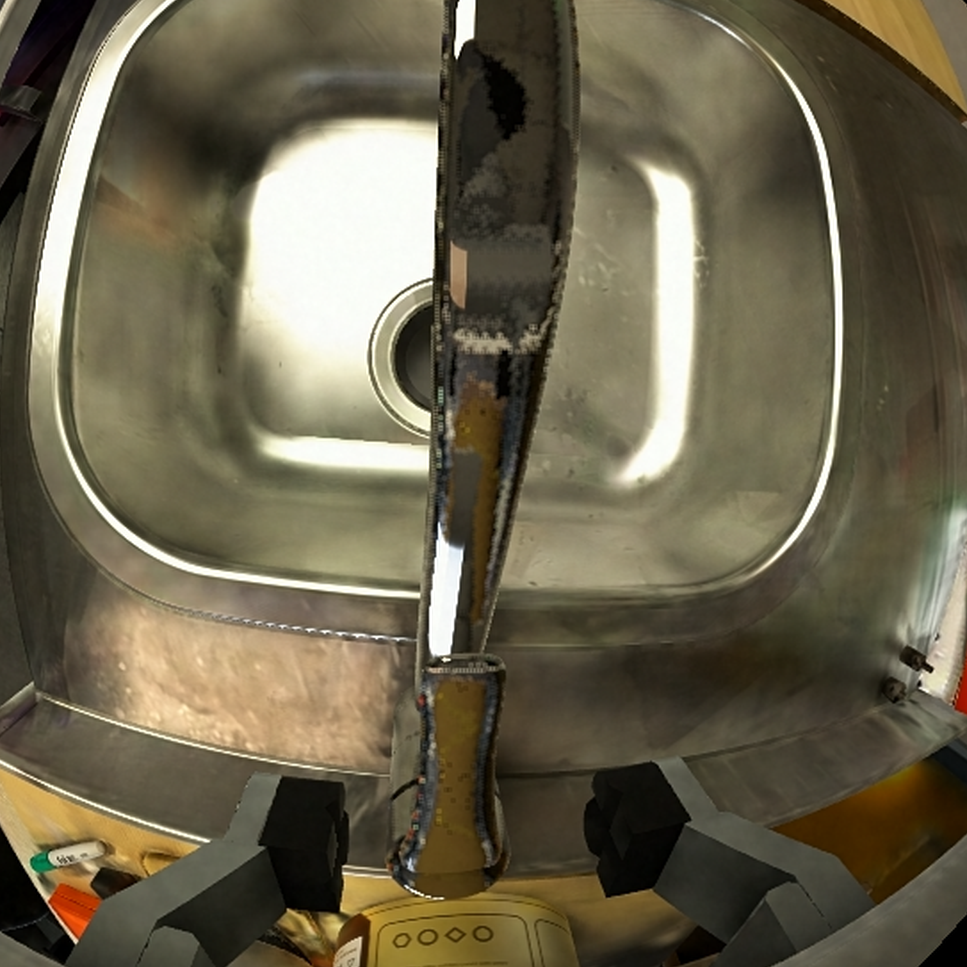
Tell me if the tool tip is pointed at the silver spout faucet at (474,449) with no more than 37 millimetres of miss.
Nope.
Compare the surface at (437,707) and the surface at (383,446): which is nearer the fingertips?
My pick is the surface at (437,707).
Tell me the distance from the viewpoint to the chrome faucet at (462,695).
Around 96 millimetres.
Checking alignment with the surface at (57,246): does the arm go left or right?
Looks like left.
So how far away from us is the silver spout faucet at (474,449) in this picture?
107 millimetres or so.
